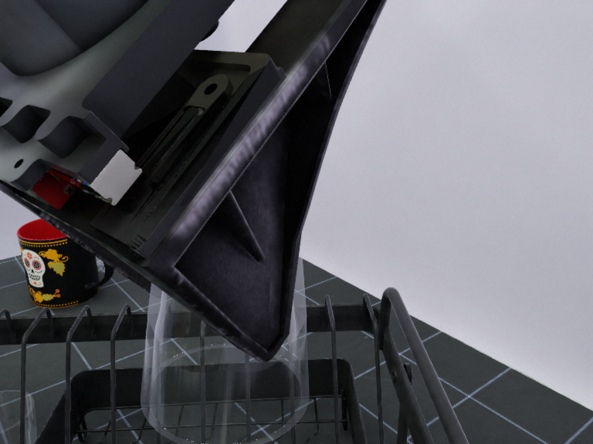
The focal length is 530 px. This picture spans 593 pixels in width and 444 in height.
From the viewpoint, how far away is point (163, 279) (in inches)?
4.01

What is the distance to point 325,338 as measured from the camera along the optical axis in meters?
0.716

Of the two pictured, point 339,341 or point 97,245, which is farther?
point 339,341

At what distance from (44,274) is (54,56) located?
0.741 metres

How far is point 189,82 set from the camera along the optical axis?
0.122m

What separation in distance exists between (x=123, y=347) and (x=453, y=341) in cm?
44.1

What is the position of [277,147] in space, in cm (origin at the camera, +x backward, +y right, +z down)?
(-14.4, -0.5, -2.0)

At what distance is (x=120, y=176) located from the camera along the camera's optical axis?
0.101m

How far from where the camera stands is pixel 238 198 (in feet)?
0.452

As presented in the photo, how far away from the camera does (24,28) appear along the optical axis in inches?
4.23

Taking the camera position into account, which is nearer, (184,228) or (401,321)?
(184,228)

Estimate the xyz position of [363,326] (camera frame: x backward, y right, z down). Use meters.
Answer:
(-0.306, 0.039, 0.061)

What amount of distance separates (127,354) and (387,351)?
0.499 meters

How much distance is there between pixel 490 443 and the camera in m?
0.538

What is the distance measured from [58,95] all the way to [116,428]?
0.498 meters

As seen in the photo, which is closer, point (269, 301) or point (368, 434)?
point (269, 301)

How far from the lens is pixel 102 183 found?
3.87 inches
